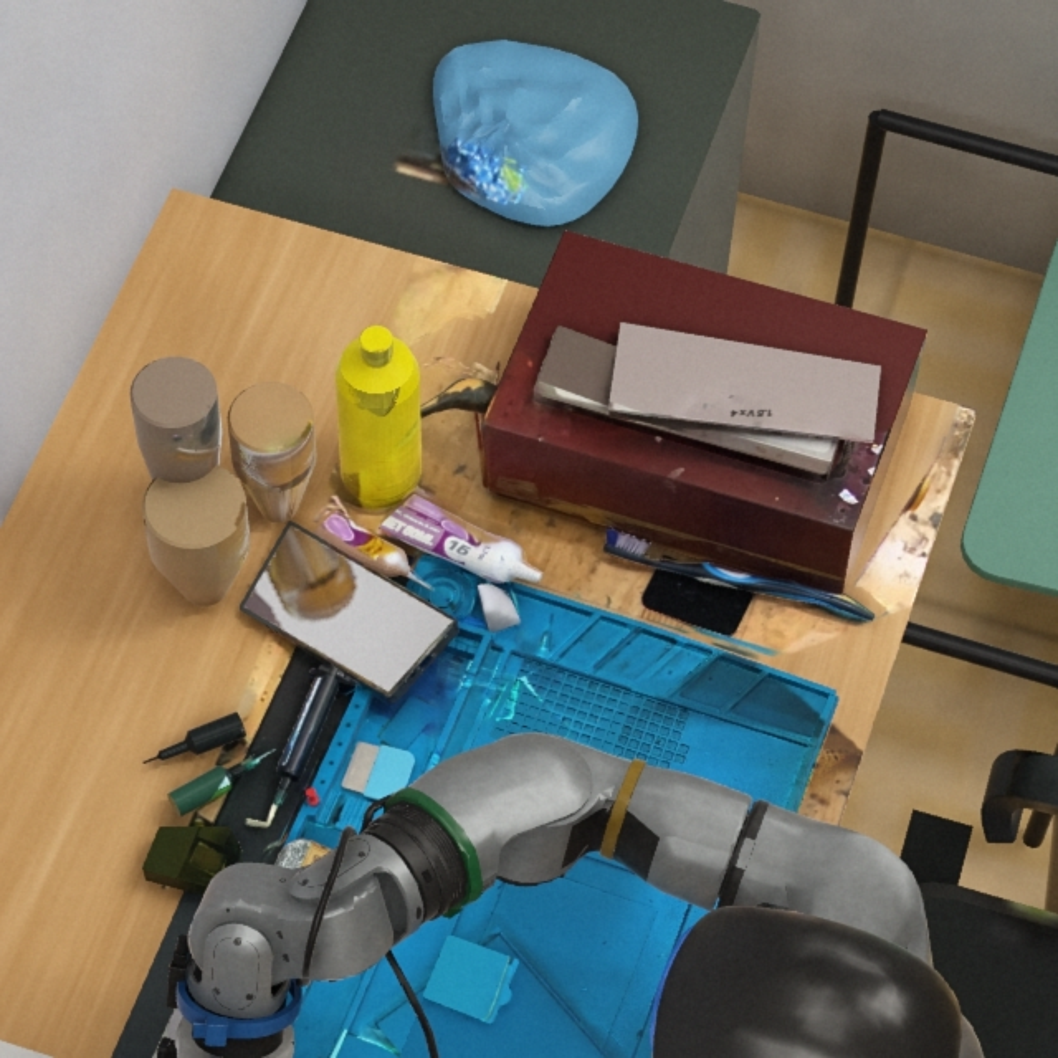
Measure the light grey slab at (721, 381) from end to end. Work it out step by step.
True span ≈ 17.9 cm
Endpoints: (615, 366), (877, 404)
Apparent span = √((877 − 615)² + (404 − 366)²) = 265 px
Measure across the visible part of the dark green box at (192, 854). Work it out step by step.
True span ≈ 4.3 cm
Endpoints: (192, 826), (192, 892)
Apparent span = 892 − 826 = 66 px
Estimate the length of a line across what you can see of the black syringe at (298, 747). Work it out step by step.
True span ≈ 12.3 cm
Endpoints: (259, 828), (338, 668)
Apparent span = √((338 − 259)² + (828 − 668)²) = 178 px
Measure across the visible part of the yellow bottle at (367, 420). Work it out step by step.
True span ≈ 5.6 cm
Endpoints: (337, 421), (419, 419)
Apparent span = √((419 − 337)² + (421 − 419)²) = 82 px
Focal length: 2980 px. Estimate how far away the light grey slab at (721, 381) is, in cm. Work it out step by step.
Distance from the camera = focal length × true span / apparent span = 2980 × 17.9 / 265 = 201.3 cm
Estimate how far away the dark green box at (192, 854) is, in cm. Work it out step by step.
Distance from the camera = focal length × true span / apparent span = 2980 × 4.3 / 66 = 194.2 cm
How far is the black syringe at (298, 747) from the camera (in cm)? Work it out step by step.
Distance from the camera = focal length × true span / apparent span = 2980 × 12.3 / 178 = 205.9 cm
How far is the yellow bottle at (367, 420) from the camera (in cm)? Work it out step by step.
Distance from the camera = focal length × true span / apparent span = 2980 × 5.6 / 82 = 203.5 cm
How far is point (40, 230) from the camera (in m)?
1.975
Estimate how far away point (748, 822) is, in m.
1.600
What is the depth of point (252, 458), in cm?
198.1
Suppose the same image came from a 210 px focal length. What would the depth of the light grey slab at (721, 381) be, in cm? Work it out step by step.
Distance from the camera = focal length × true span / apparent span = 210 × 17.9 / 265 = 14.2 cm
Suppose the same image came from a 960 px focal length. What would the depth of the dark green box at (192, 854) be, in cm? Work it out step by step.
Distance from the camera = focal length × true span / apparent span = 960 × 4.3 / 66 = 62.5 cm
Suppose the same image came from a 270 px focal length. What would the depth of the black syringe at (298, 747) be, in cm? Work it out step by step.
Distance from the camera = focal length × true span / apparent span = 270 × 12.3 / 178 = 18.7 cm
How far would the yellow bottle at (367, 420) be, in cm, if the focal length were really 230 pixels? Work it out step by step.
Distance from the camera = focal length × true span / apparent span = 230 × 5.6 / 82 = 15.7 cm
